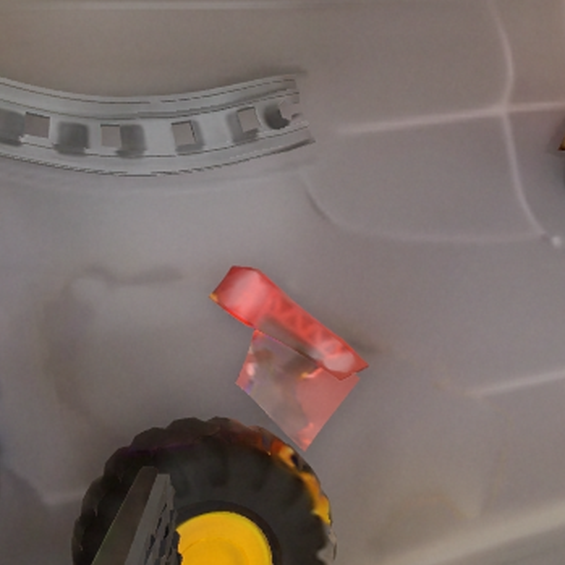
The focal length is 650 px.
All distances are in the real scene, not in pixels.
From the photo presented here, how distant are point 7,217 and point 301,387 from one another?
11.6 centimetres

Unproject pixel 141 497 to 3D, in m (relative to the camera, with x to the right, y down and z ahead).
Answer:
(-0.024, 0.037, 0.112)

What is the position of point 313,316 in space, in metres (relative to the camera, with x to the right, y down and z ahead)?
(0.012, 0.013, 0.244)

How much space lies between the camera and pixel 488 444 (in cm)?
26.3

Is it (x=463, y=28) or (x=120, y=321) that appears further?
(x=463, y=28)

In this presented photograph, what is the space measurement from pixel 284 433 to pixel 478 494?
0.089 metres

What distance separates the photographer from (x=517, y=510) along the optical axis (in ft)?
0.873

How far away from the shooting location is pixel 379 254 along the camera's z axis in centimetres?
25.0

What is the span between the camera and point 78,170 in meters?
0.228

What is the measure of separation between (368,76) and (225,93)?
0.180 ft

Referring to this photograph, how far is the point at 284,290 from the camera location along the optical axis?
242 millimetres

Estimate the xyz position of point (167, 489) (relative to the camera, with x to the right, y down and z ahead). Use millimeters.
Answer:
(-21, 38, 118)

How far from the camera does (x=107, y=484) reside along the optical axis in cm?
20.5

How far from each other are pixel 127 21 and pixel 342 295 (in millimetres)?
121

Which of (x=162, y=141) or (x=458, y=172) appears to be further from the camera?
(x=458, y=172)

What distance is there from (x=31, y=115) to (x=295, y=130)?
0.292 feet

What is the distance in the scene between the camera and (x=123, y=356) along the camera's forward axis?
231 mm

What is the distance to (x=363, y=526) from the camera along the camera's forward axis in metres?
0.253

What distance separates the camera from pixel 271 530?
8.22 inches

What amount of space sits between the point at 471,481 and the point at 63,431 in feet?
0.527
